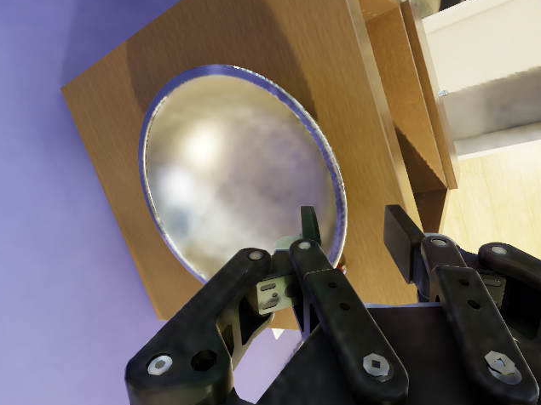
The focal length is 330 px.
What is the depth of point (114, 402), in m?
0.443
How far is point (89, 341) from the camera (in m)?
0.433
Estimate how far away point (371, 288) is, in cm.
30.7
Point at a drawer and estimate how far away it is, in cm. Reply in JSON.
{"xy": [418, 55], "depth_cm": 58.1}
